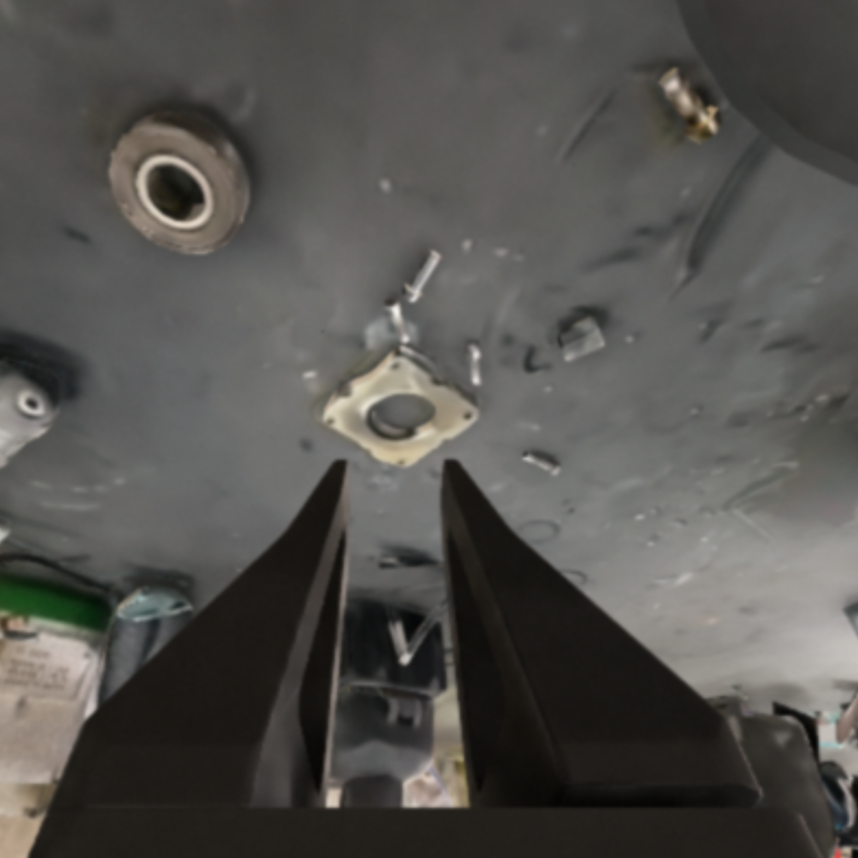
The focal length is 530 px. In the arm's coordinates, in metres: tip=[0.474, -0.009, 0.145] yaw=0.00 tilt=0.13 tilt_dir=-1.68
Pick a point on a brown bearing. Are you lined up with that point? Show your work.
Brown bearing: pixel (204, 222)
Where the gripper would land: (396, 301)
Offset right in the image ≈ -0.054 m
Offset up in the image ≈ 0.031 m
Image right, in the arm's axes = (cos(yaw), sin(yaw)) = (cos(0.00), sin(0.00)) = (1.000, 0.000)
Image up, in the arm's axes = (-sin(yaw), cos(yaw)) = (0.000, 1.000)
Move = offset right × image right + offset up × image up = -0.054 × (1.000, 0.000) + 0.031 × (0.000, 1.000) = (-0.054, 0.031) m
Target = tip + move = (0.474, -0.009) + (-0.054, 0.031) = (0.420, 0.022) m
Length of the move = √((-0.054)² + 0.031²) = 0.062 m
Lined up (within 0.02 m)? 0.062 ≥ 0.02, so no
